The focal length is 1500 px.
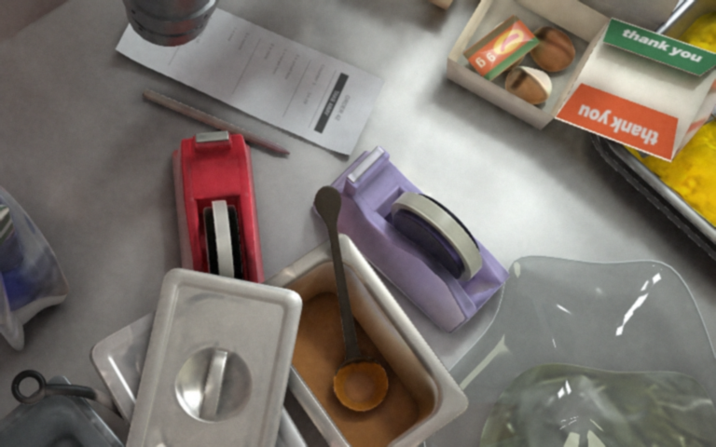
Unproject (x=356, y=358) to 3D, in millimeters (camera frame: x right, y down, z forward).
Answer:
(-1, 112, 1253)

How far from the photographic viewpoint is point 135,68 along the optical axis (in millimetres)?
1352

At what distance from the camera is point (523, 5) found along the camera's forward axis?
1400mm

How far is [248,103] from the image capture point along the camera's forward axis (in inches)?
53.05

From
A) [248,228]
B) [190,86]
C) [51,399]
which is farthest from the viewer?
[190,86]

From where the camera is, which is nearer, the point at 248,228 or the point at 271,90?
the point at 248,228

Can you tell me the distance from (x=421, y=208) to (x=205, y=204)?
19.1 cm

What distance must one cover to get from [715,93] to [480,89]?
210 millimetres

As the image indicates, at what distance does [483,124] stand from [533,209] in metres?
0.092

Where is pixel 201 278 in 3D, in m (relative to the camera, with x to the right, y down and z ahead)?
(-0.123, 0.044, 1.186)

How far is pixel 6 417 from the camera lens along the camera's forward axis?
1158 millimetres

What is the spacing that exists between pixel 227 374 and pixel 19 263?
0.187 metres

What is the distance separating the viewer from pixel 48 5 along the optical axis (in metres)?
2.205

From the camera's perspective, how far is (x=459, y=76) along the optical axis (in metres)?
1.355

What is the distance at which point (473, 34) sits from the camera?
138.9 cm

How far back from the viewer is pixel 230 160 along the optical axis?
127.3cm

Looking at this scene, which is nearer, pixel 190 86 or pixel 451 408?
pixel 451 408
